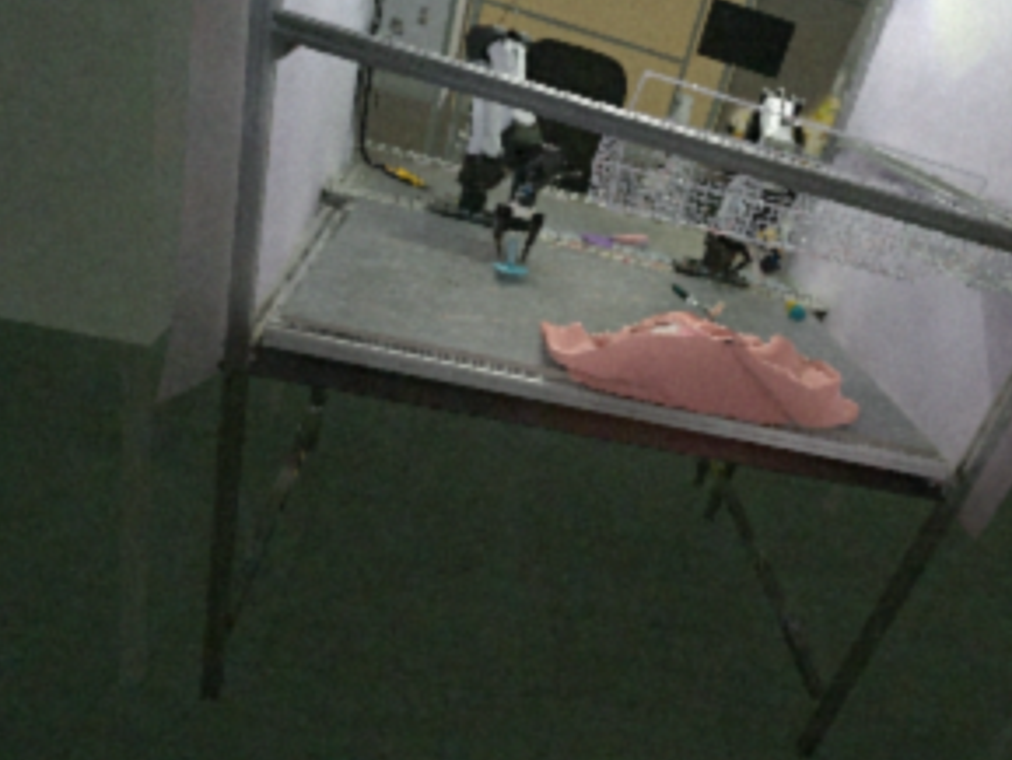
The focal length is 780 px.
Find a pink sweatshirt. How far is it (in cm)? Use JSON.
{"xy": [674, 365], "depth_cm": 117.7}
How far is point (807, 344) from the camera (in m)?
1.693
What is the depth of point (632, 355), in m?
1.161
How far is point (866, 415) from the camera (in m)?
1.424
